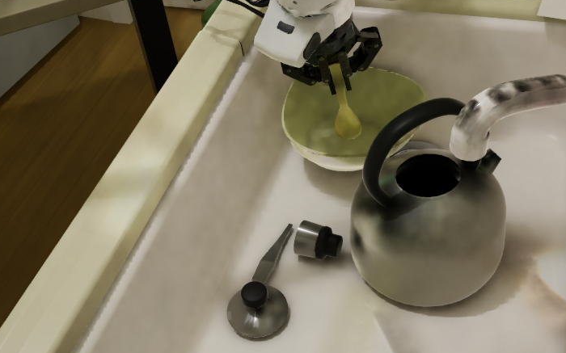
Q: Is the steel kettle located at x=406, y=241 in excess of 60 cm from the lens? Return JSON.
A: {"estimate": true}
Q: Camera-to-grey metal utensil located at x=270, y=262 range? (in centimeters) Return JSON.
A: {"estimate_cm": 87.8}
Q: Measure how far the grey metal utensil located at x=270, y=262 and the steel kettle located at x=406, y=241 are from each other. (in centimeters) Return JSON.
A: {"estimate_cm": 19.3}
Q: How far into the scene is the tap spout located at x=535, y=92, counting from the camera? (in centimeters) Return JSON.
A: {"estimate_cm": 48.7}
